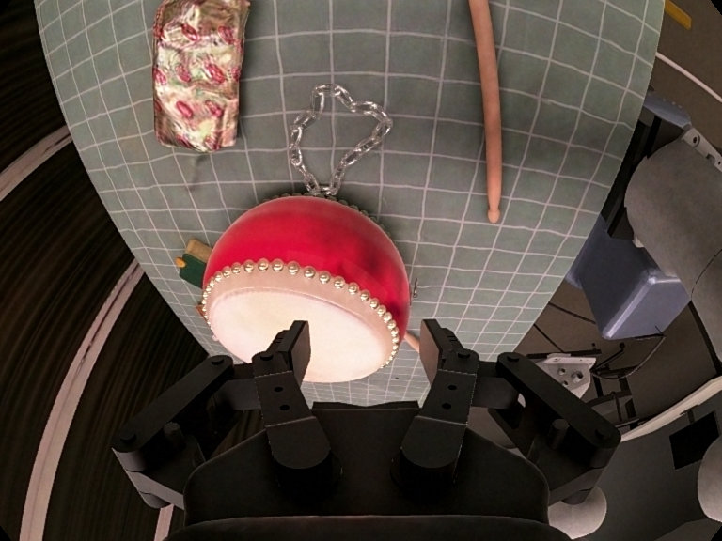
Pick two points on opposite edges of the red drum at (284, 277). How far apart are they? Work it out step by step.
Real span ≈ 20.5 cm
Edges: (210, 253), (408, 318)
Span in pixels = √((408 − 210)² + (318 − 253)²) = 208 px
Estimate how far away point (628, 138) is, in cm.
21.6
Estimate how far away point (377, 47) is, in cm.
20.8
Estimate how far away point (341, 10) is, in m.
0.186
